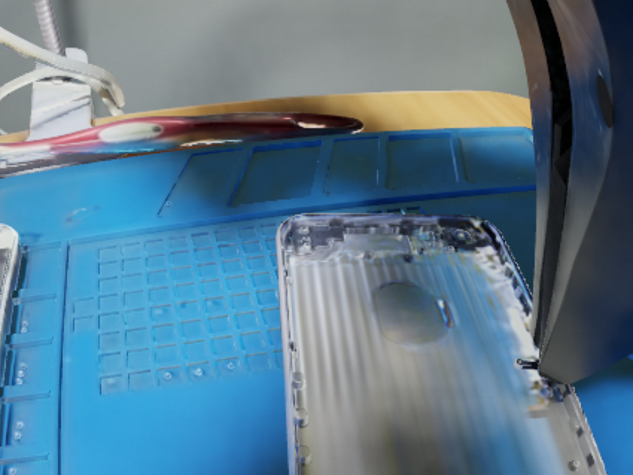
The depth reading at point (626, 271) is 8.9 centimetres.
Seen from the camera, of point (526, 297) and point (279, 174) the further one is point (279, 174).
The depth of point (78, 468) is 11.5 centimetres.
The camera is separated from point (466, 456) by 12.4 centimetres.
